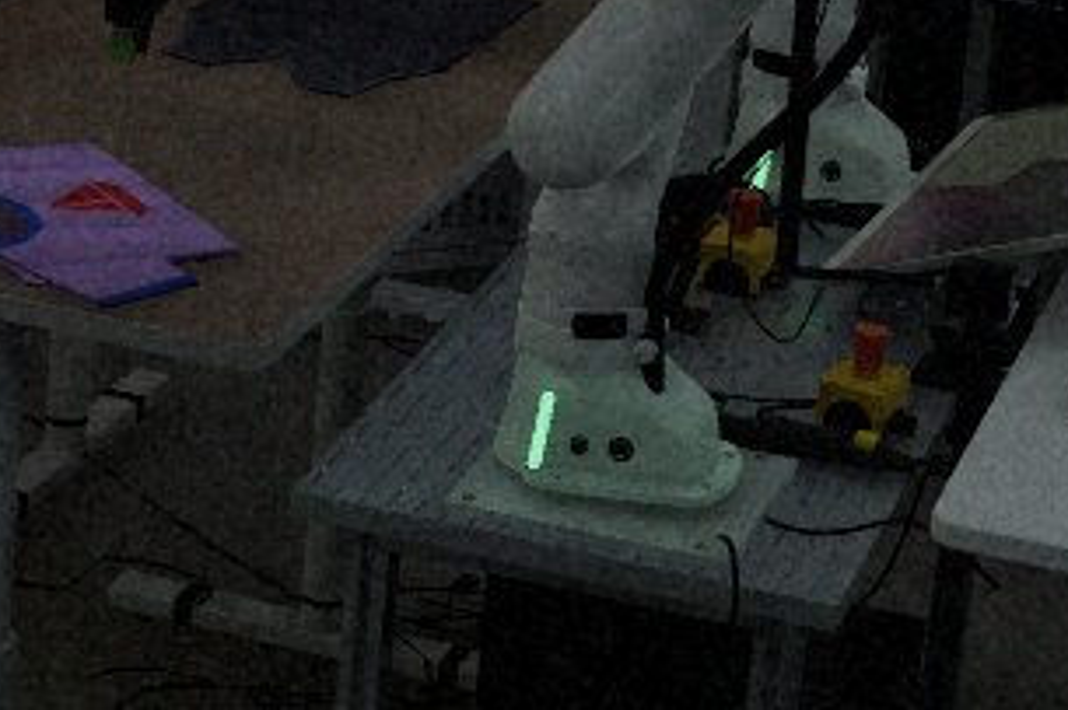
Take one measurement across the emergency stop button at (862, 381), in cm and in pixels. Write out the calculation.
True size ~ 8.8 cm
Opposite edges: (819, 381), (909, 381)
Size in the image = 909 - 819 = 90 px
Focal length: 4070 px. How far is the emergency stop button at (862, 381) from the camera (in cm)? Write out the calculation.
Depth = focal length * true size / size in the image = 4070 * 8.8 / 90 = 398.0 cm
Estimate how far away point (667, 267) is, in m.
3.59
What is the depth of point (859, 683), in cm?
442.3
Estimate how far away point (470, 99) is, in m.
4.22
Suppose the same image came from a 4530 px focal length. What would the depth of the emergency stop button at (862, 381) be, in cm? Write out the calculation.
Depth = focal length * true size / size in the image = 4530 * 8.8 / 90 = 442.9 cm
